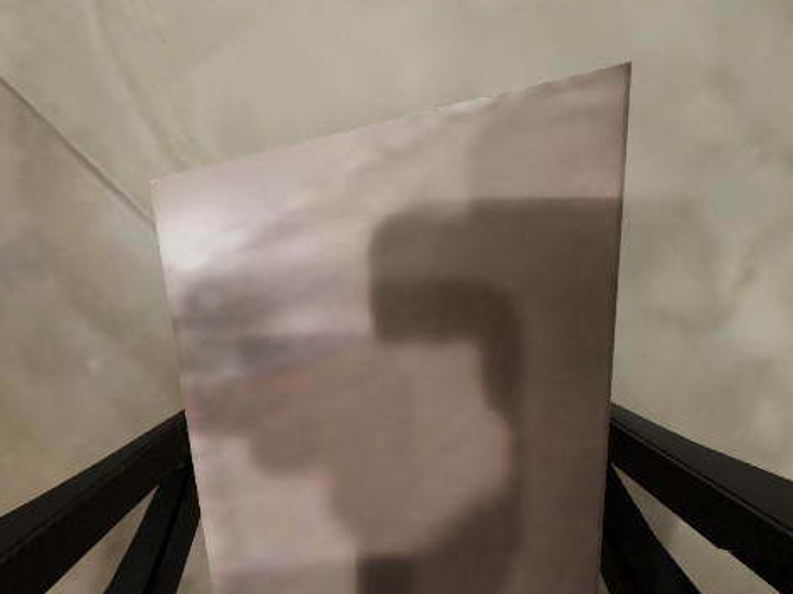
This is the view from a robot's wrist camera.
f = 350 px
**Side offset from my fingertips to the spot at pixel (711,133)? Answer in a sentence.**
Relative to the jaws, the side-to-side position of the spot at pixel (711,133) is 4.3 inches to the right.

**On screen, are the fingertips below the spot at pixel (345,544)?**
No.

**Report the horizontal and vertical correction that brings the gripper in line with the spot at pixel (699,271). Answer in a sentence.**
To face the spot at pixel (699,271) head-on, the hand should translate 4.2 inches to the right and 1.1 inches up.

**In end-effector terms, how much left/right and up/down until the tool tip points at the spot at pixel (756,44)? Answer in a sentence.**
The gripper is lined up with the spot at pixel (756,44) once it moves 4.8 inches to the right and 3.7 inches up.

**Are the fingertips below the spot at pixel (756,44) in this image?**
Yes.

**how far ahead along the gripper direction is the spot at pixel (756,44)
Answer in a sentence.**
The forward offset of the spot at pixel (756,44) from the gripper's fingertips along the tool axis is 2.1 inches.

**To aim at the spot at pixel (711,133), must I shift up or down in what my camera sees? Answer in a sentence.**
In the gripper's camera frame, the direction toward the spot at pixel (711,133) is up.

